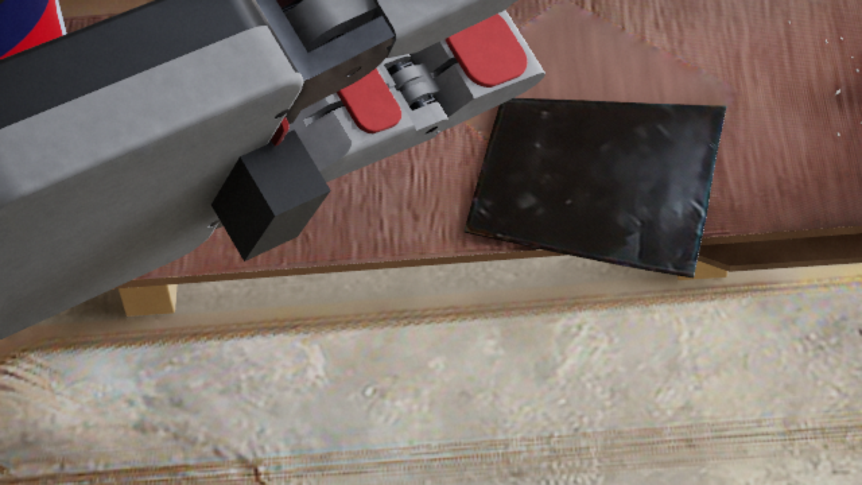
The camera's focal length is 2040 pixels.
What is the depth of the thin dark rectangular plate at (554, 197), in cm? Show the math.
Physical size ≈ 9.9 cm
Opposite edges: (486, 151), (709, 192)
Size in pixels = sqrt((709 - 486)^2 + (192 - 151)^2) = 227 px
Distance = focal length * physical size / size in pixels = 2040 * 9.9 / 227 = 89.0 cm
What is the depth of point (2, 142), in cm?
58.0
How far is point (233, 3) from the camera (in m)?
0.62
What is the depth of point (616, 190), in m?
0.88
